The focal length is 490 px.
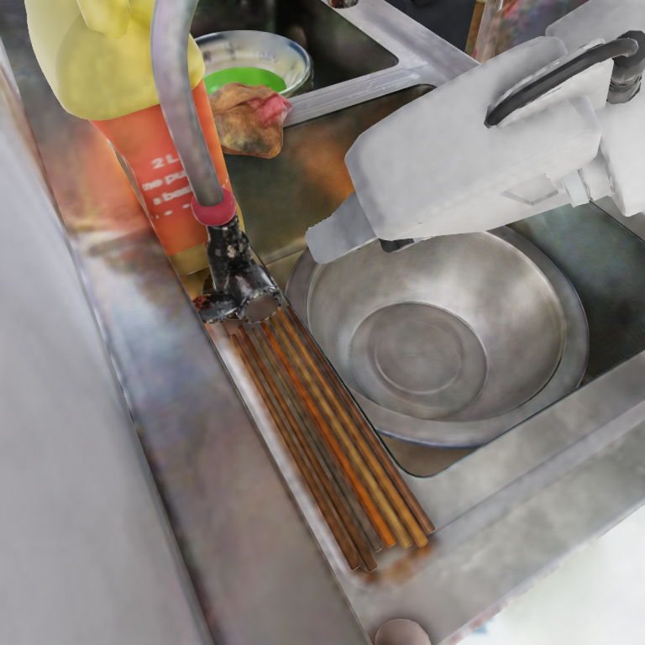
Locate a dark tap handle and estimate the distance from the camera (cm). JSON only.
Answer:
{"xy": [248, 288], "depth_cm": 34.8}

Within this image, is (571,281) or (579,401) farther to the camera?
(571,281)

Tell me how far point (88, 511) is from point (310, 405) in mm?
234

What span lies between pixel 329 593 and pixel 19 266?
0.162m

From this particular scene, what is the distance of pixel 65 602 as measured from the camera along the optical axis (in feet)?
0.263

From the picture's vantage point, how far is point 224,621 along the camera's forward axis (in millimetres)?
189

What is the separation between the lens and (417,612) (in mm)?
266

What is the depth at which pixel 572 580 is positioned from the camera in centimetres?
98.1

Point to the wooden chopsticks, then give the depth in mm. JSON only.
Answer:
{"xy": [410, 496], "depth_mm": 304}

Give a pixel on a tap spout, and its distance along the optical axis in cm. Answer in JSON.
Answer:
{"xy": [164, 49], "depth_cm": 24.0}

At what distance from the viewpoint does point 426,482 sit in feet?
1.037

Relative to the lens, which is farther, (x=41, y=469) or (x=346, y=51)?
(x=346, y=51)

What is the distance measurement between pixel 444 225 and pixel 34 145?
30.2cm

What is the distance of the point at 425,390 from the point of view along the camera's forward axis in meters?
0.556

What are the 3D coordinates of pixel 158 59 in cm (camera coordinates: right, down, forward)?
(-8.1, -13.0, 24.4)

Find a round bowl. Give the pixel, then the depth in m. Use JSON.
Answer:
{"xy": [293, 68], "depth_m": 0.825}

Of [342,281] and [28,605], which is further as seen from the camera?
[342,281]

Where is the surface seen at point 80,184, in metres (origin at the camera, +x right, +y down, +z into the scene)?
(-0.169, -0.096, 0.343)

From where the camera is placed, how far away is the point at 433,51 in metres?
0.636

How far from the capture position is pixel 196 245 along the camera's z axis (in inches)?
15.56

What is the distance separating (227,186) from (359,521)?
25.7 centimetres
